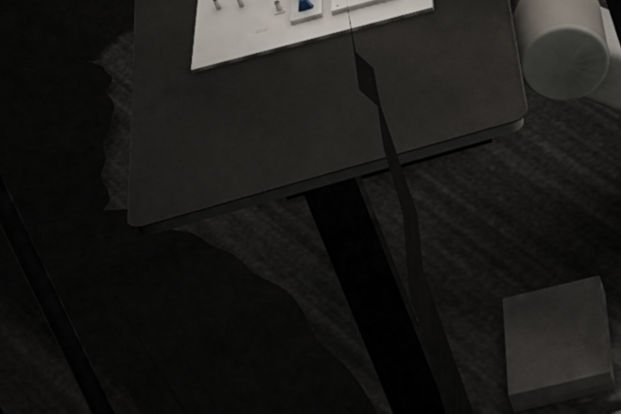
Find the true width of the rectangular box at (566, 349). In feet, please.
Approximately 0.6 feet

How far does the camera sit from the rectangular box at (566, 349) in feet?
Approximately 15.3 feet

